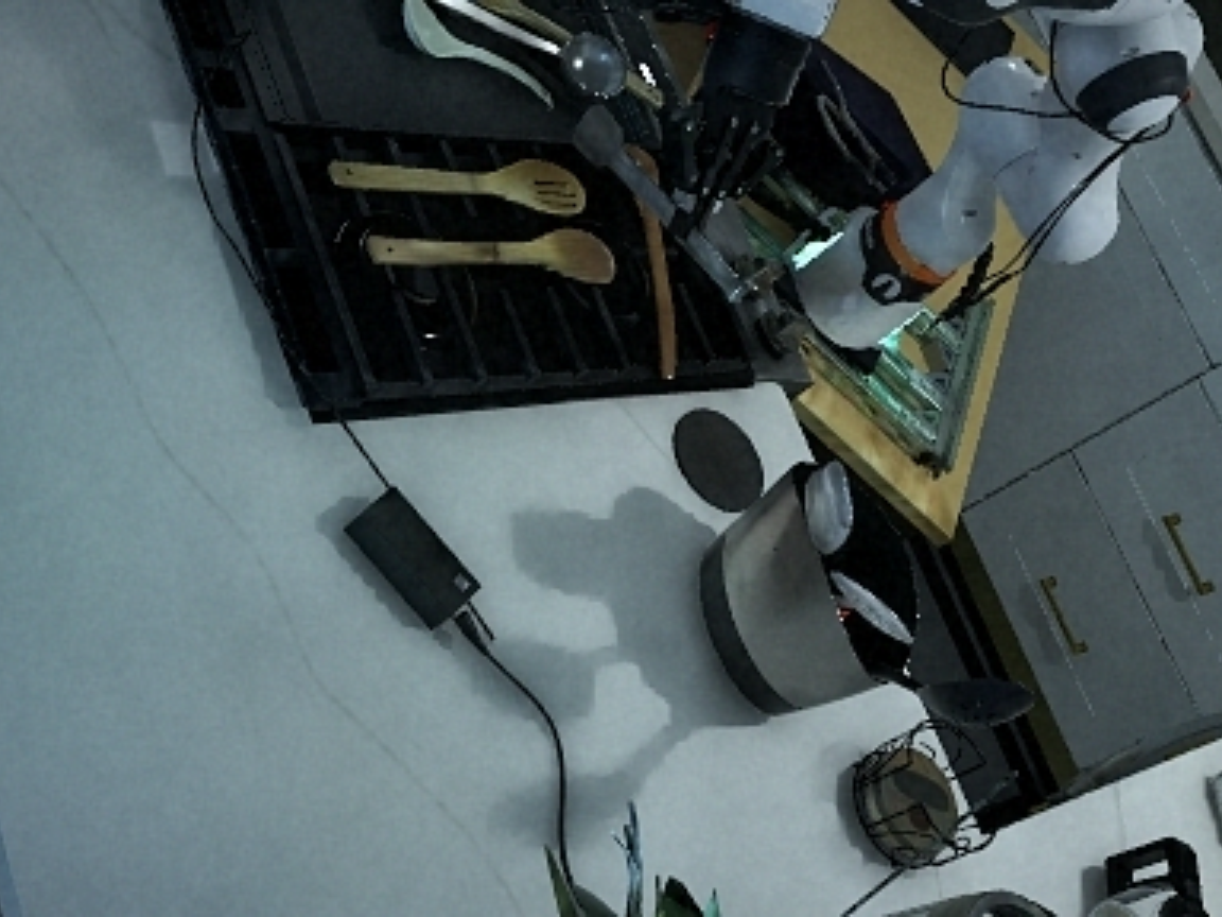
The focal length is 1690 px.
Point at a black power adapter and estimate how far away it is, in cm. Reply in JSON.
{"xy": [389, 523], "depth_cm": 134.1}
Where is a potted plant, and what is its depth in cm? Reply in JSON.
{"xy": [631, 864], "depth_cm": 107.5}
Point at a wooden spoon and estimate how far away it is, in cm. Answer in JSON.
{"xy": [561, 256], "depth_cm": 159.9}
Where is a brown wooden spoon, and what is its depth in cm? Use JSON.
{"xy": [666, 332], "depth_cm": 163.3}
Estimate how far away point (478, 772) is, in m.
1.322
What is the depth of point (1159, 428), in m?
2.922
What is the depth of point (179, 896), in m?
1.132
